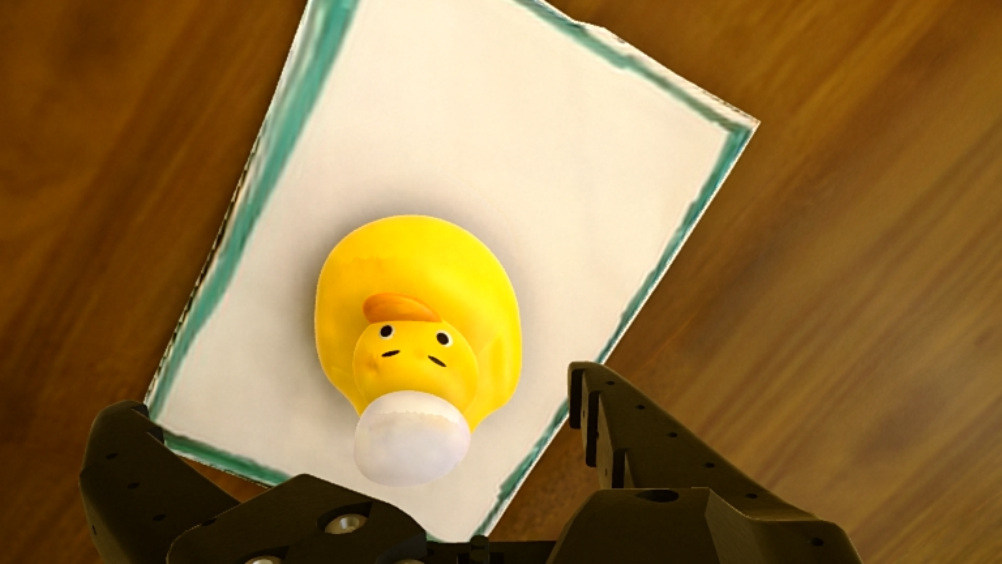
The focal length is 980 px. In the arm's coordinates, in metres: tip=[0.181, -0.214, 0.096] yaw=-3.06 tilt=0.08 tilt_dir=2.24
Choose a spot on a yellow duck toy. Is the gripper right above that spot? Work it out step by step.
Yellow duck toy: pixel (420, 360)
Going straight down, the gripper lands at: (481, 220)
Error right in the picture: about -0.014 m
Error up in the picture: about -0.010 m
Picture right, in the arm's axes = (cos(yaw), sin(yaw)) = (cos(-3.06), sin(-3.06)) = (-0.997, -0.082)
Picture up, in the arm's axes = (-sin(yaw), cos(yaw)) = (0.082, -0.997)
Move = error right * picture right + error up * picture up = -0.014 * (-0.997, -0.082) + (-0.010) * (0.082, -0.997) = (0.013, 0.011) m
Target = tip + move = (0.181, -0.214) + (0.013, 0.011) = (0.194, -0.203) m
Distance to move = sqrt(0.013^2 + 0.011^2) = 0.017 m
Lined up (within 0.02 m)? 0.017 < 0.02, so yes
